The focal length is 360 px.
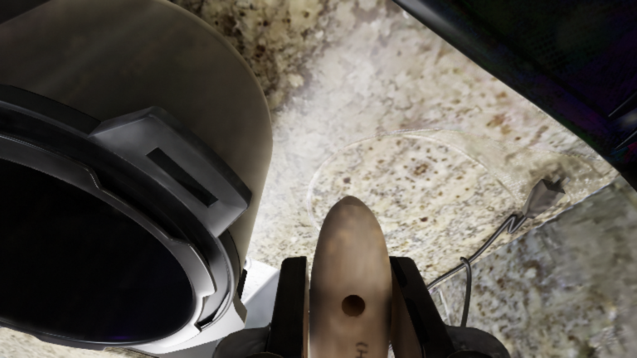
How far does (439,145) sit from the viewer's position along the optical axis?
14.80 inches

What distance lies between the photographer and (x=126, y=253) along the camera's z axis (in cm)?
33.8

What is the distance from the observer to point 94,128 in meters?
0.160

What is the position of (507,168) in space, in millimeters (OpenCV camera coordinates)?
(207, -11, 391)

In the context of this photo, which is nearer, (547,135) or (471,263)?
(547,135)

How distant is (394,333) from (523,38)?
0.237m

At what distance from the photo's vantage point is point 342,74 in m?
0.330

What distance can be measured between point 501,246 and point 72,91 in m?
0.493

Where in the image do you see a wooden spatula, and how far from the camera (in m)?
(339, 319), 0.088 m

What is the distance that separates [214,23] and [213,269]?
0.684 ft

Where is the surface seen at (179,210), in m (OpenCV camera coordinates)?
(-0.075, 0.017, 0.192)

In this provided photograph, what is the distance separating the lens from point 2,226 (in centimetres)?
28.7

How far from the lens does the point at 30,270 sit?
11.48 inches

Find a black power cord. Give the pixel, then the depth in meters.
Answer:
(555,191), 0.384 meters

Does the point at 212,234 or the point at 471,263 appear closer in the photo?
the point at 212,234

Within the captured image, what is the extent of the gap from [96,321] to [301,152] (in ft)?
0.788

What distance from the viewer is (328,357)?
94 millimetres

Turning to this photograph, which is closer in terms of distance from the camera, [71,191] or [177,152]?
[177,152]

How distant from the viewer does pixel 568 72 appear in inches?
10.19
